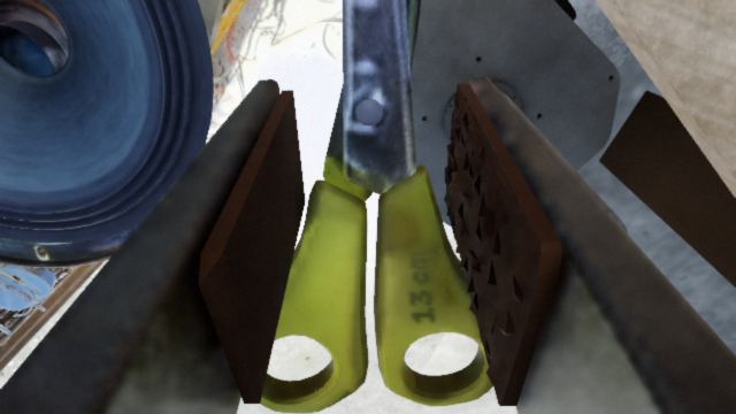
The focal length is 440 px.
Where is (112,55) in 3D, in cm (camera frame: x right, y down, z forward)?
(-11.9, -7.0, 20.5)

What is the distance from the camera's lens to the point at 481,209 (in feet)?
0.198

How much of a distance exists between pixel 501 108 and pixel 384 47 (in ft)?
0.070

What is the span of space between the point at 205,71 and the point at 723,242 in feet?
3.951

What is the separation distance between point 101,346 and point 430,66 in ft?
3.574

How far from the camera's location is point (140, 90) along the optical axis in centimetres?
20.5

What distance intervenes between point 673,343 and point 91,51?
9.96 inches

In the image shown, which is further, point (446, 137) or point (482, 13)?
point (446, 137)

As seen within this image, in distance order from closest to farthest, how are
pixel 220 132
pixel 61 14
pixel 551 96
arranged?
pixel 220 132 < pixel 61 14 < pixel 551 96

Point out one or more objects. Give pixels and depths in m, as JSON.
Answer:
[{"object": "yellow handled scissors", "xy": [330, 309], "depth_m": 0.096}]

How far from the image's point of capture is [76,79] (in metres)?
0.223

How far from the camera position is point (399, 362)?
10.5 cm

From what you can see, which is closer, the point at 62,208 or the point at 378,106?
the point at 378,106

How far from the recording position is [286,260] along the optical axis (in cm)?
7.2

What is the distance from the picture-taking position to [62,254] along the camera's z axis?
0.253 meters

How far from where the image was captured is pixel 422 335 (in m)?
0.101

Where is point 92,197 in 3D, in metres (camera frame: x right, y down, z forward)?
(-0.141, -0.005, 0.226)

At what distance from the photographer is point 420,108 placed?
3.619ft
